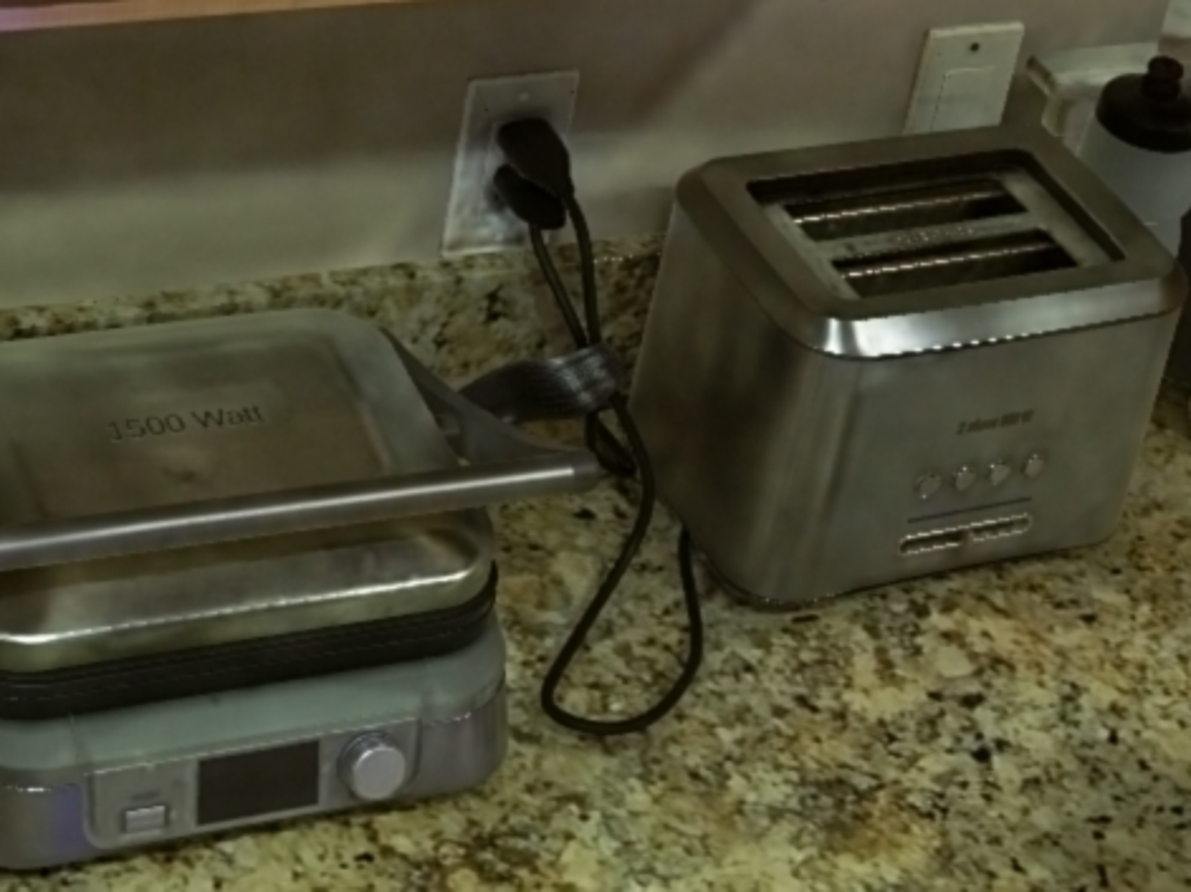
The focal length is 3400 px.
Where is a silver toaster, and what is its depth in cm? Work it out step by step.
Location: (848, 301)
Opposite edges: (629, 397), (1172, 332)
Apparent size = √((1172 - 629)² + (397 - 332)²) = 547 px
True size ≈ 30.8 cm
Depth = focal length · true size / apparent size = 3400 · 30.8 / 547 = 191.4 cm
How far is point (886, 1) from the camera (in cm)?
199.2
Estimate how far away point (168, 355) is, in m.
1.742
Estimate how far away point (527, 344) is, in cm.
199.2
